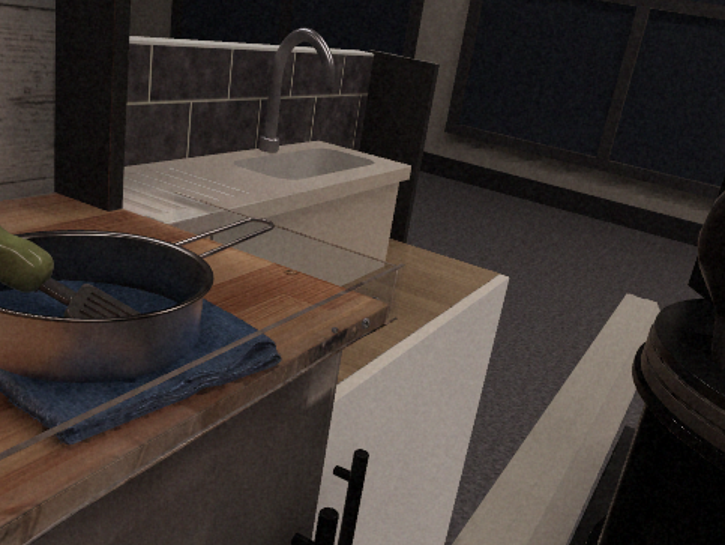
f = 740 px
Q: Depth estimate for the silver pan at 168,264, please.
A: 345 mm
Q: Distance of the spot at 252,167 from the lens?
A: 712 mm
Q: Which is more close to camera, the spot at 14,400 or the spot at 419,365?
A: The spot at 14,400
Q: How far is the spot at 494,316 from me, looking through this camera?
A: 868 mm
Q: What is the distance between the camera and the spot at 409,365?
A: 656 mm
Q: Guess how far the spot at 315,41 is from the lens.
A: 689 mm
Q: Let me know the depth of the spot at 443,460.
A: 863 mm
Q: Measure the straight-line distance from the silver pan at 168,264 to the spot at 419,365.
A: 377 mm
